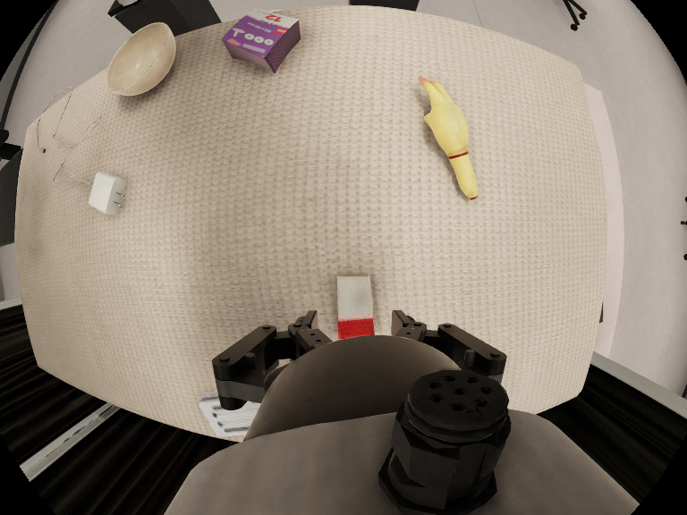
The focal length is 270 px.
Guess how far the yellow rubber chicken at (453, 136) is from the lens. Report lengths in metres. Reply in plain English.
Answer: It's roughly 0.234 m from the lens.
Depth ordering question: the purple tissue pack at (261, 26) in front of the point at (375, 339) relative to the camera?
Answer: Nope
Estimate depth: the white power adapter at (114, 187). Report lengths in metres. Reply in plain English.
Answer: 0.245 m from the camera.
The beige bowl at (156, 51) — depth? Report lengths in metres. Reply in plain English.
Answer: Depth: 0.238 m.
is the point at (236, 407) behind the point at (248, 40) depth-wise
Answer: Nope
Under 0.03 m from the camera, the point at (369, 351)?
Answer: Nope
